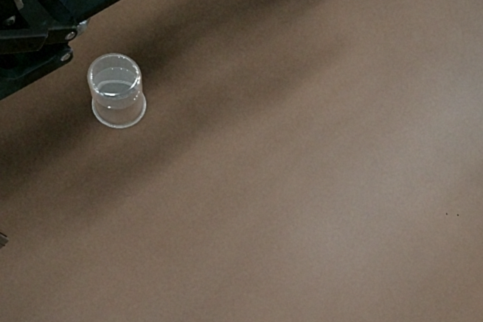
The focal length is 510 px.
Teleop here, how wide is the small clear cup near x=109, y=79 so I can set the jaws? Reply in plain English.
Just about 43 millimeters.
